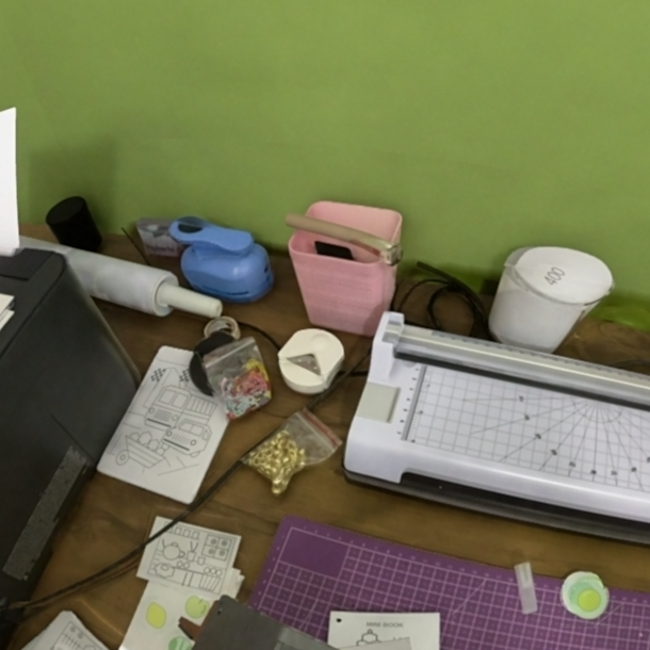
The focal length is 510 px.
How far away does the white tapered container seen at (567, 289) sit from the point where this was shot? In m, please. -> 0.39 m.
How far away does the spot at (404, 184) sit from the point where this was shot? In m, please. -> 0.46 m.
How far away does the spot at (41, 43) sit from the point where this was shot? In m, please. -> 0.45 m.
